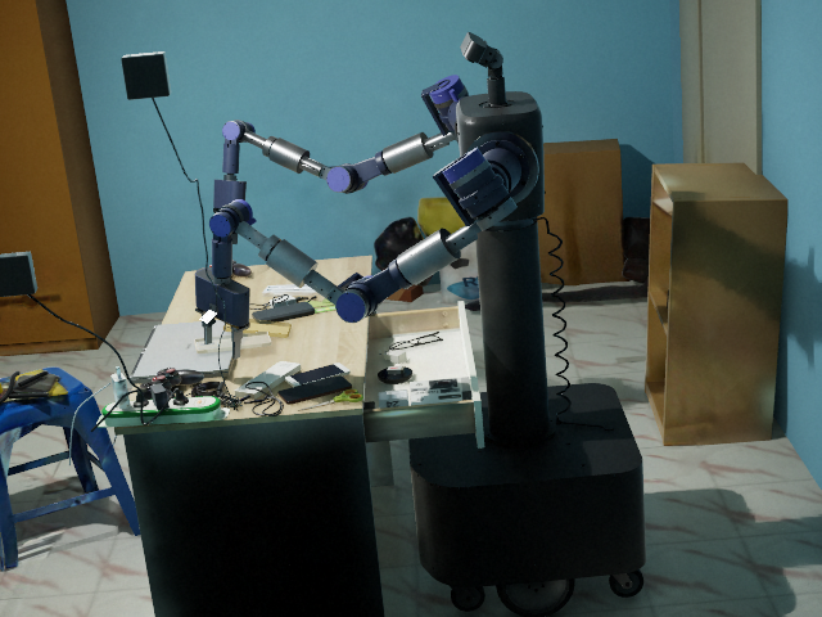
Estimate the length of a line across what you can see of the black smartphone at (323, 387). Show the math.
Physical span: about 16.2 cm
Edge pixels: (281, 398), (348, 381)
Span in pixels = sqrt((348 - 281)^2 + (398 - 381)^2) = 69 px
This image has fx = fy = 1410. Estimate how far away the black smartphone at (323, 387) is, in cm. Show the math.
Distance from the camera = focal length * physical span / span in pixels = 1410 * 16.2 / 69 = 331.0 cm
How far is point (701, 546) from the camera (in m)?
3.89
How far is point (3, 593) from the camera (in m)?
4.00
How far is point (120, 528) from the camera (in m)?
4.30
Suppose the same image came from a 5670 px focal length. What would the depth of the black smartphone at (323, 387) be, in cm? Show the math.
Distance from the camera = focal length * physical span / span in pixels = 5670 * 16.2 / 69 = 1331.2 cm
